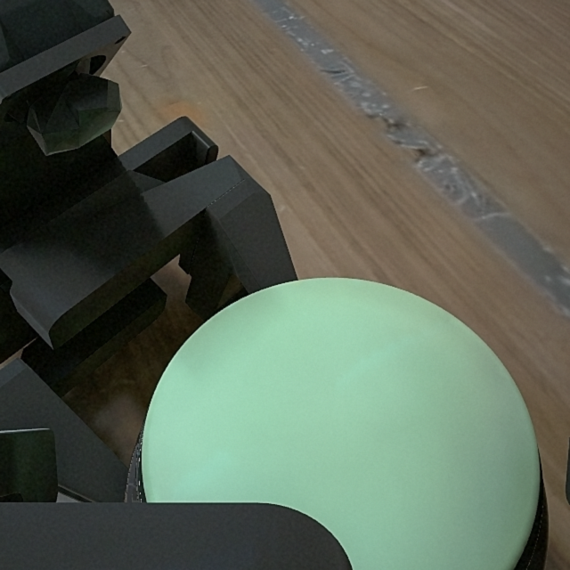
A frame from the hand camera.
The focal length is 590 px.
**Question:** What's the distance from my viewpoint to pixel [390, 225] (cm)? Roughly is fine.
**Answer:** ~26 cm.

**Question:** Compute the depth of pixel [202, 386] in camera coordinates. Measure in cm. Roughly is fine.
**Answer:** ~11 cm.

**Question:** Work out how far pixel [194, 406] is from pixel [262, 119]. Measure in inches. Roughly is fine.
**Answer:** ~9 in.

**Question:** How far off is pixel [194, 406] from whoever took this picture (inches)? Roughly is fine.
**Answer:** ~4 in.

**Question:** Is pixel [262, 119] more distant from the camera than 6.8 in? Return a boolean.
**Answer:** True

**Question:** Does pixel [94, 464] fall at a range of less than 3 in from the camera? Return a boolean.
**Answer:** False

